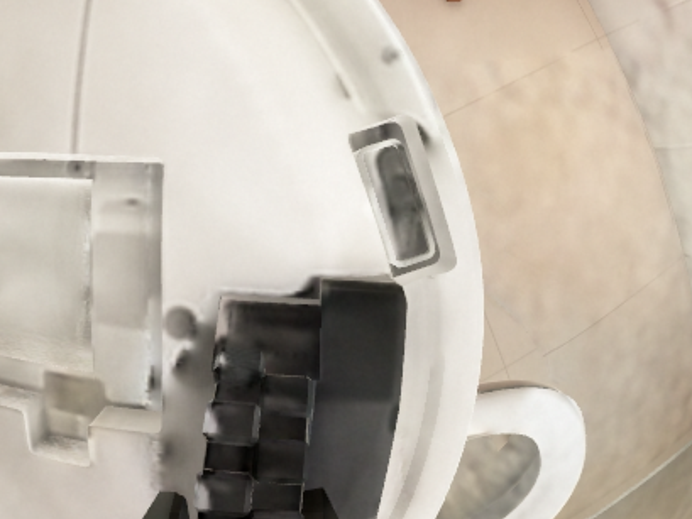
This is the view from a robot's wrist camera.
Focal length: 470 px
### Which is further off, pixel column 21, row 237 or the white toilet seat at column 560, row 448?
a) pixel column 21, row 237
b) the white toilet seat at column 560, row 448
b)

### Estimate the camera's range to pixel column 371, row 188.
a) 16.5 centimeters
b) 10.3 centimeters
b)

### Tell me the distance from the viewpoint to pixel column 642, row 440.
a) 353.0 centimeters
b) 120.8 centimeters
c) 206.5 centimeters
b)

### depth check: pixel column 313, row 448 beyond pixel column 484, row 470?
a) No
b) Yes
a)

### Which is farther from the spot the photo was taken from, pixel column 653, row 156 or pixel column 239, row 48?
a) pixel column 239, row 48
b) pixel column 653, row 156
b)

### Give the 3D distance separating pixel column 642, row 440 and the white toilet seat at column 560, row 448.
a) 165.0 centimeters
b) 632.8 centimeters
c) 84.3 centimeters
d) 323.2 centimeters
c)

